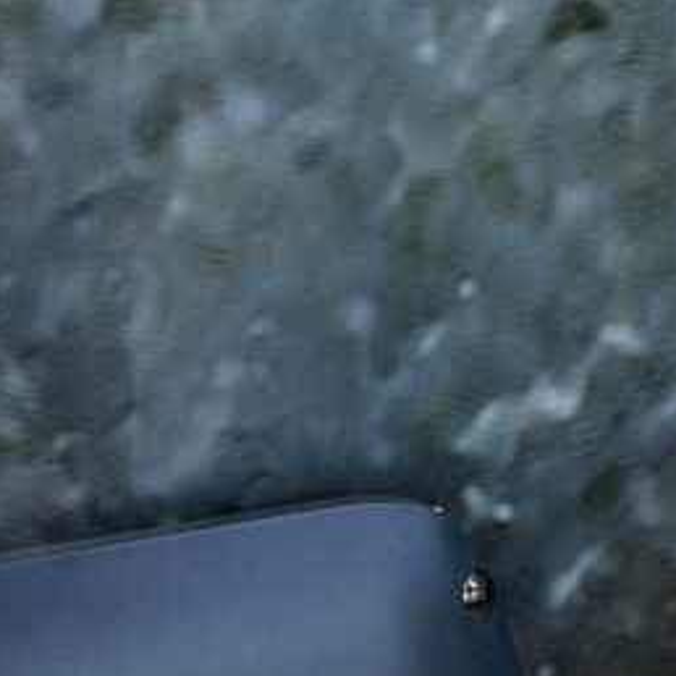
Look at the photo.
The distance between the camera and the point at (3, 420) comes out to 0.219 meters.
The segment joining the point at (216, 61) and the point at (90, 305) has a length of 0.039 meters.
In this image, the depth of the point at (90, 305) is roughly 0.221 meters.
